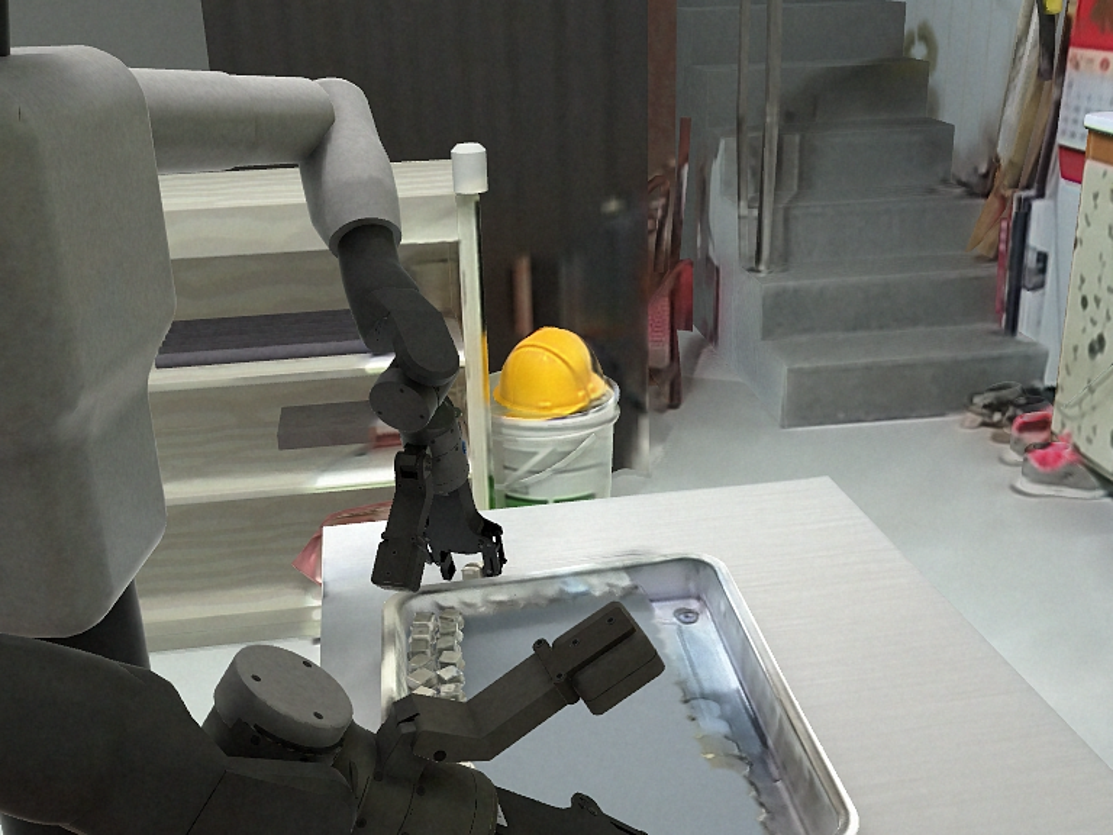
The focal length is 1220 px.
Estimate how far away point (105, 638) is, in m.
0.90
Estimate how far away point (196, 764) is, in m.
0.48
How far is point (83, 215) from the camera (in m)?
0.77
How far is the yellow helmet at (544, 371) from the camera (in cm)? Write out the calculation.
Actual size ≈ 21.5 cm
Edge pixels: (501, 371), (602, 371)
Size in pixels = 602 - 501 = 101 px
Depth = focal length * actual size / size in pixels = 1220 * 21.5 / 101 = 259.7 cm
